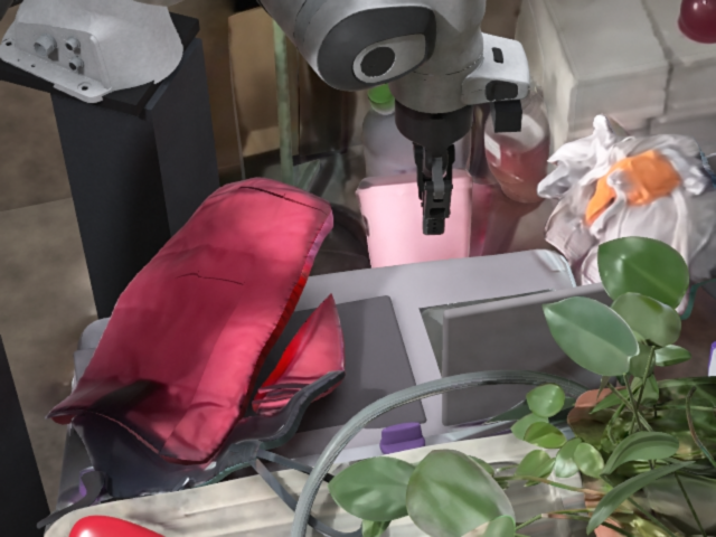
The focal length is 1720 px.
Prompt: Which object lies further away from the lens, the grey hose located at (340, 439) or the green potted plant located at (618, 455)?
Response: The grey hose is further away.

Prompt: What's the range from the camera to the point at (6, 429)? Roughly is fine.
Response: It's roughly 1.9 m from the lens.

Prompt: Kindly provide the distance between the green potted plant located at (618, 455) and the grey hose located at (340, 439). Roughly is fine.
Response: The distance is about 0.4 m.

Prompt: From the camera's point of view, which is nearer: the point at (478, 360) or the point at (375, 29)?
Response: The point at (375, 29) is closer to the camera.

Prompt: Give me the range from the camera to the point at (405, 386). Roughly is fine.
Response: It's 1.9 m away.

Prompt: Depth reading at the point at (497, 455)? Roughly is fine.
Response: 1.7 m from the camera.

